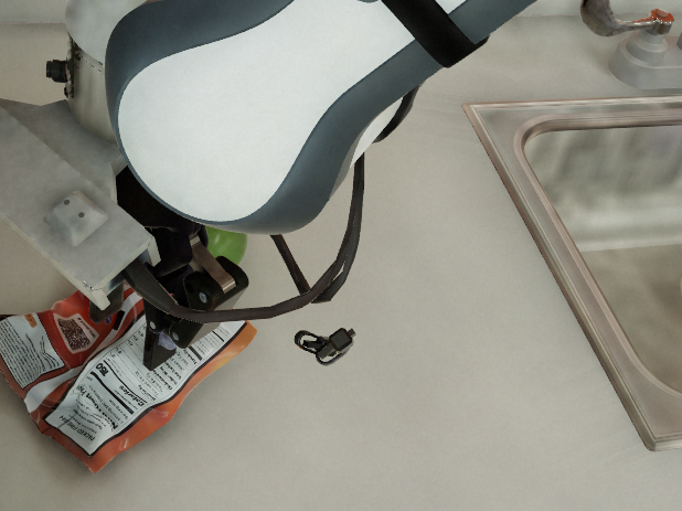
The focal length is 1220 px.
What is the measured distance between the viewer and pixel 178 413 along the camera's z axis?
76.5 centimetres

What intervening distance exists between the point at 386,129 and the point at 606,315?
44.7cm

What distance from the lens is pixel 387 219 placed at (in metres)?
0.926

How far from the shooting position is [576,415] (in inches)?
32.34

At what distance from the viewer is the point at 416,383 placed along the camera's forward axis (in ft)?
2.678

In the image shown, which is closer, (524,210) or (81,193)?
(81,193)

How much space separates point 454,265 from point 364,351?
0.381 ft

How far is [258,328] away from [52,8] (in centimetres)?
36.5

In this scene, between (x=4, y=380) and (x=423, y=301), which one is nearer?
(x=4, y=380)

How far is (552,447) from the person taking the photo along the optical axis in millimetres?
798

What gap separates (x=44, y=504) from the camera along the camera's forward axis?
0.703 meters

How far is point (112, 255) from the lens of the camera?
528mm

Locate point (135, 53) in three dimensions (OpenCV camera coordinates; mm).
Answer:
(-72, -70, 427)

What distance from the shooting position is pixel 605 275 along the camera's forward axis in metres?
1.098

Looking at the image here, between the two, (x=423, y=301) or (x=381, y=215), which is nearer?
(x=423, y=301)

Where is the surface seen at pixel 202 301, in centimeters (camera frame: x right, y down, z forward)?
(-7.2, 2.4, 63.8)

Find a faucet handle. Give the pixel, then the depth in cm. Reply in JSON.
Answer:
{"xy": [589, 10], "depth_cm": 102.5}

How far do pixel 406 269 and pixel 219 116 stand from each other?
0.486 metres
